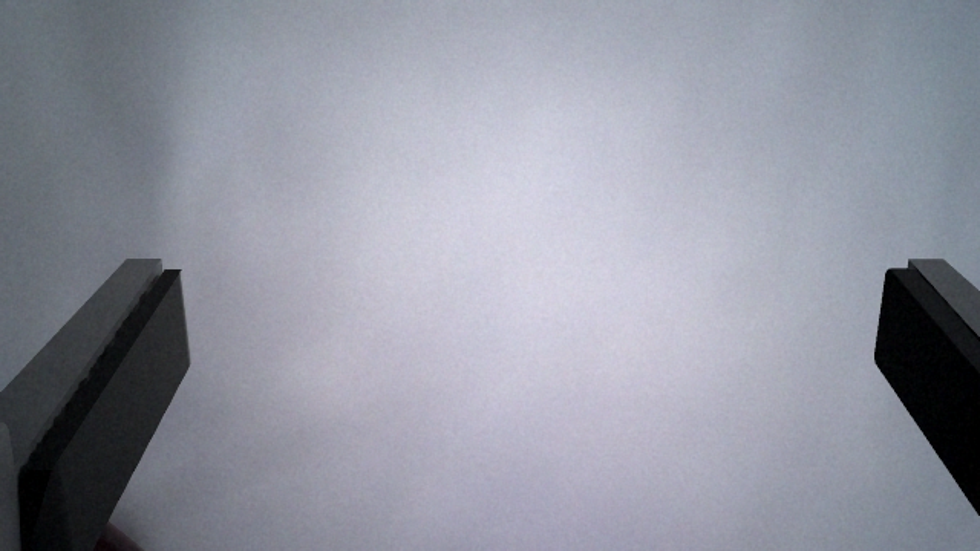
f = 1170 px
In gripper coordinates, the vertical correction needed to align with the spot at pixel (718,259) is 14.3 centimeters down.
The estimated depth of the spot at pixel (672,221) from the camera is 53.0 centimeters.
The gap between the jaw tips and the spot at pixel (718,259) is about 42.1 centimeters.
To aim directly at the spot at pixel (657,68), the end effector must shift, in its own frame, down.
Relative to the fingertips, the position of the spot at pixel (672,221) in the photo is higher.
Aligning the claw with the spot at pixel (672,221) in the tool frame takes 7.7 centimeters to the right and 12.1 centimeters down.
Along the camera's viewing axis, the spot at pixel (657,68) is 49.8 centimeters out.
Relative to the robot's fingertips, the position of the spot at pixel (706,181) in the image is higher.
